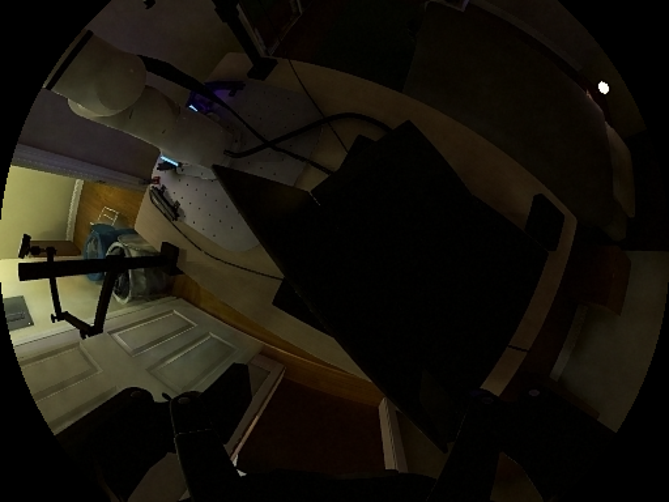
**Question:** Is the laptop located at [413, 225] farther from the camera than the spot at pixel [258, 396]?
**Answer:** No.

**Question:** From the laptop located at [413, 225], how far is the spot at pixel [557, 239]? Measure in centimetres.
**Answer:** I get 43.5 cm.

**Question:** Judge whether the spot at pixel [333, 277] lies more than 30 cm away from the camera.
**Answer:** No.

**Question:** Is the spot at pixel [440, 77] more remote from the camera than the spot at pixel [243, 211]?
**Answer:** Yes.

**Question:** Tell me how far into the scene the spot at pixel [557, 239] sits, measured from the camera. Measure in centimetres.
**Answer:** The depth is 39.2 cm.

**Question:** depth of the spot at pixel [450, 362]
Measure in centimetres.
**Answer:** Close to 37.8 cm.

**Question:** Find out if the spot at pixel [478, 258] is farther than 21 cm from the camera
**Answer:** Yes.

